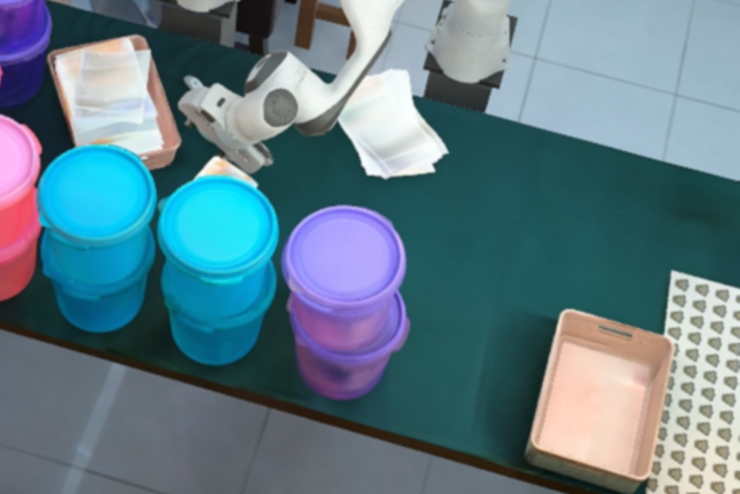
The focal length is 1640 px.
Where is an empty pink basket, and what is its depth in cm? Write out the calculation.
Pixel: (582, 370)
Edge pixels: (587, 465), (622, 324)
Apparent span = √((622 − 587)² + (465 − 324)²) = 145 px
Actual span ≈ 28.1 cm
Distance from the camera = focal length × actual span / apparent span = 1640 × 28.1 / 145 = 317.8 cm
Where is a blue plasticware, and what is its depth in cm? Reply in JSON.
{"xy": [62, 277], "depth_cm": 301.5}
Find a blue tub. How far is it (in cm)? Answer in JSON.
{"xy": [183, 282], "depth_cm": 290.6}
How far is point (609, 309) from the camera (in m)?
3.256
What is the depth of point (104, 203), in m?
2.908
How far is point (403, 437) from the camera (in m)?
3.113
